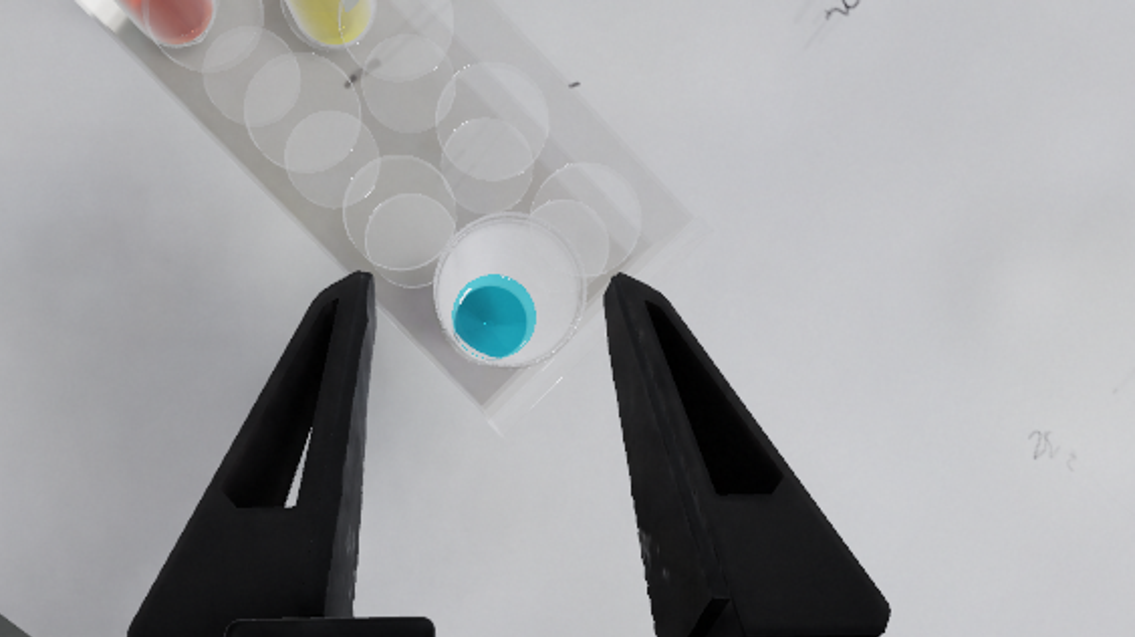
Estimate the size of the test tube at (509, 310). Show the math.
Physical span ≈ 3.1 cm
Endpoints: (509, 212), (509, 370)
Apparent span = 370 − 212 = 158 px
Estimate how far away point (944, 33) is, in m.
0.25
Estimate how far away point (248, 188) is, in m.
0.24
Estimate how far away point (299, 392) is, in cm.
10.0
